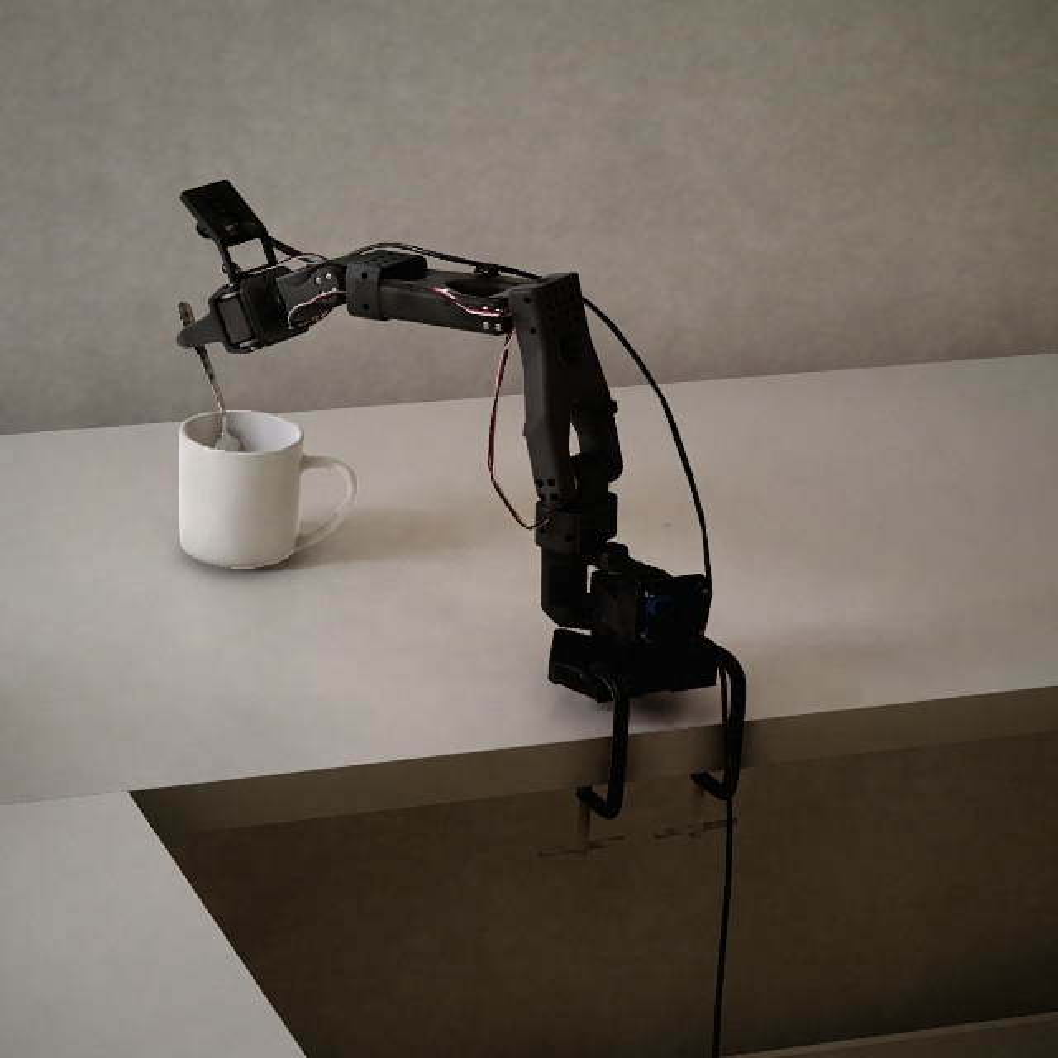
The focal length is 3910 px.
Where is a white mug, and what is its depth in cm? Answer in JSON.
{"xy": [240, 514], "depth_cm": 266.2}
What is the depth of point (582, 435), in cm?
252.6
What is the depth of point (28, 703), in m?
2.462
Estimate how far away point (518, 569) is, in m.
2.718
